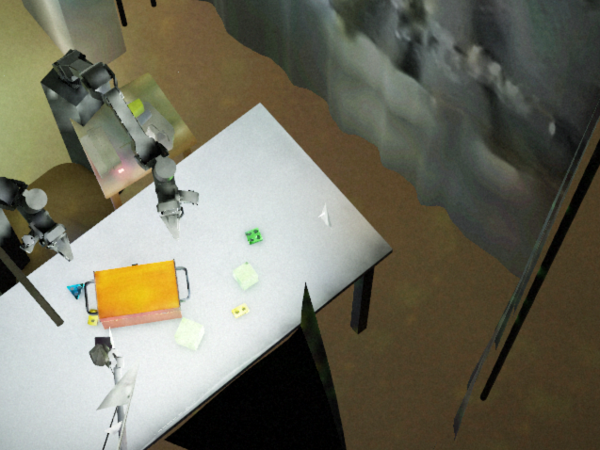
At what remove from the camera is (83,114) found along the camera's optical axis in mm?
4017

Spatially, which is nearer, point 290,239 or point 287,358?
point 287,358

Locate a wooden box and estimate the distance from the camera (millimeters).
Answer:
(121, 288), 3626 millimeters

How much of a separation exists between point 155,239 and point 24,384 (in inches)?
21.28

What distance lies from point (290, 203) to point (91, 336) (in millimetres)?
673

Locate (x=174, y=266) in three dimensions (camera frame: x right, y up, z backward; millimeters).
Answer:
(-342, -114, -3650)

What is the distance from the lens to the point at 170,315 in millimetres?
3663

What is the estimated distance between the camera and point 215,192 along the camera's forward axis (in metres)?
3.837

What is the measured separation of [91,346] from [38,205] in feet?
1.429

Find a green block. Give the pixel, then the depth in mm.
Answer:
(251, 277), 3685 mm

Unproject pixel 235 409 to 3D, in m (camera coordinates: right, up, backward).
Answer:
(-0.168, -0.475, -3.449)

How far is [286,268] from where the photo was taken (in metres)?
3.748

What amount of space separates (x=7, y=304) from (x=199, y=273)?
0.539 meters

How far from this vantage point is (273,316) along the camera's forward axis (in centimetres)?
369.6

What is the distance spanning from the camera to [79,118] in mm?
4018

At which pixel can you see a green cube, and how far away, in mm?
[186, 338], 3610 mm

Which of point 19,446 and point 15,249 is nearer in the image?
point 19,446

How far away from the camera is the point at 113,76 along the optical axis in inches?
142.32

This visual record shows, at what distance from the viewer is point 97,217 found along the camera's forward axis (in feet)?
14.354
